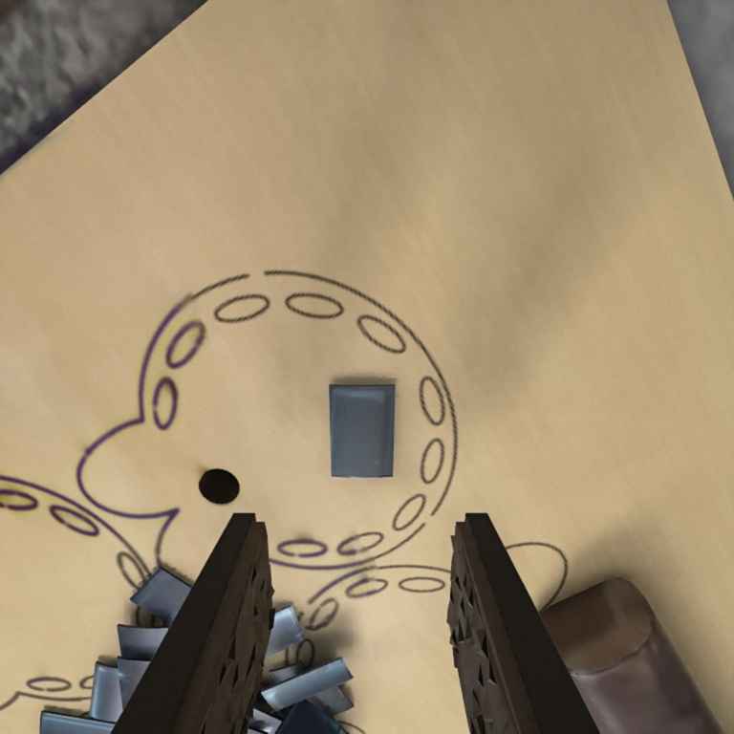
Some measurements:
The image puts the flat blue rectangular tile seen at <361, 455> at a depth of 107 millimeters.
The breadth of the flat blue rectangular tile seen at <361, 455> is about 15 millimeters.
